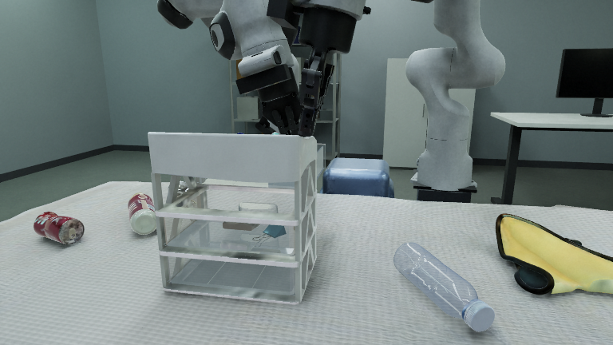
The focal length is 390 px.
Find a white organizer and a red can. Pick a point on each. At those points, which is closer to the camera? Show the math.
White organizer: pixel (270, 243), depth ≈ 54.4 cm
Red can: pixel (60, 227), depth ≈ 73.1 cm
Depths: 54.4 < 73.1
Closer: white organizer
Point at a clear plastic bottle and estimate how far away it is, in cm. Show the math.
Pixel: (414, 261)
Edges: (424, 293), (446, 266)
Size in the image = sqrt((446 - 424)^2 + (293 - 266)^2) = 35 px
True size ≈ 5.1 cm
Depth = focal length * true size / size in the image = 390 * 5.1 / 35 = 56.8 cm
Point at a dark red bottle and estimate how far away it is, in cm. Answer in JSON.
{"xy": [141, 214], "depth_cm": 77.6}
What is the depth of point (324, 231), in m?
0.810
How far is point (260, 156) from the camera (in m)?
0.508
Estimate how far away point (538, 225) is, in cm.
70.5
